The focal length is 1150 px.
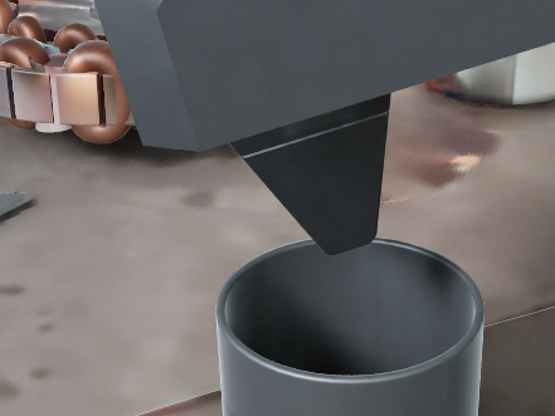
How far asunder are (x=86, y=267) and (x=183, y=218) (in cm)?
4.0

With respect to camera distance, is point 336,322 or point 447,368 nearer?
point 447,368

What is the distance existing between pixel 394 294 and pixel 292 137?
0.267 feet

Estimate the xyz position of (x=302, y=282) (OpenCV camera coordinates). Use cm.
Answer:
(0.6, 1.8, 27.5)

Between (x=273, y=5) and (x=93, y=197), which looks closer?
(x=273, y=5)

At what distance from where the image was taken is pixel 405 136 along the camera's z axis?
1.406 ft

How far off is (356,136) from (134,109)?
0.092 m

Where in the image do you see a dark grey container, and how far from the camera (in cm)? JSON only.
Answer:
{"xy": [337, 378], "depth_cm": 22.3}

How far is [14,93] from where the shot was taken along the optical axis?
38.2cm

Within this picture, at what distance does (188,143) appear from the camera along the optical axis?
4.78 inches

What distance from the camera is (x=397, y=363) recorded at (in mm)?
285

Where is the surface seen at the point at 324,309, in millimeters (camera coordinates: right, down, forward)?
(11, 25, 281)

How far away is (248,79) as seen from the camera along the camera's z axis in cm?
11.8

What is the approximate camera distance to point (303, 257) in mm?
272

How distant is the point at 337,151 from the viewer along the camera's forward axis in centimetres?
21.2

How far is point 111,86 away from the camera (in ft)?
1.233

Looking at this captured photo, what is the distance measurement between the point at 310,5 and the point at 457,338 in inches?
6.34

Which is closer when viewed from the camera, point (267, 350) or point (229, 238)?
point (267, 350)
